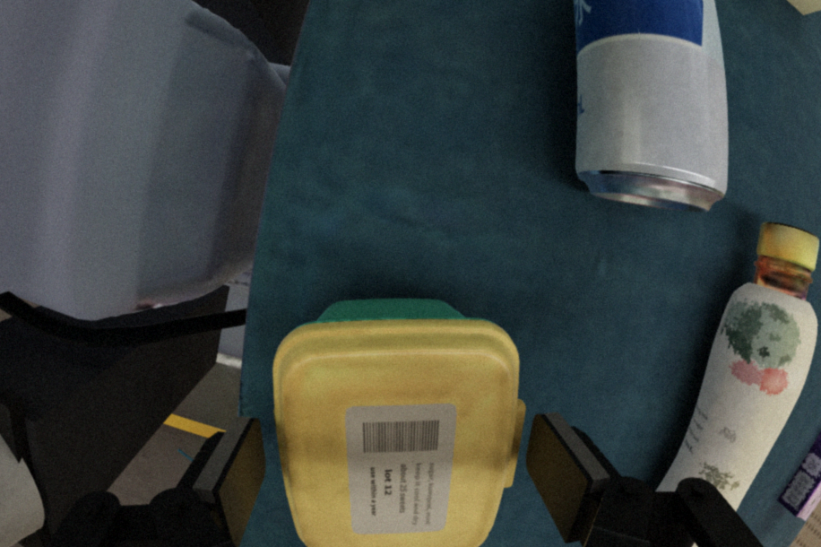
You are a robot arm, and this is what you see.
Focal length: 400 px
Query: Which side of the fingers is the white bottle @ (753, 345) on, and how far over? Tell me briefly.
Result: Maybe 17.9 centimeters right.
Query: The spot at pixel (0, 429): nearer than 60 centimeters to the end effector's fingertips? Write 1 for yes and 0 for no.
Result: 1
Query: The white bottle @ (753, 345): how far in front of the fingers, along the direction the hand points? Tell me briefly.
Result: The white bottle @ (753, 345): 1.6 centimeters.
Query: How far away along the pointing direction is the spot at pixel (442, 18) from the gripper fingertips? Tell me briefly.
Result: Looks like 5.9 centimeters.
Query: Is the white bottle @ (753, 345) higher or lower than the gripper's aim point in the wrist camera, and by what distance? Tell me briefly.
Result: A correction of 1.6 centimeters up.
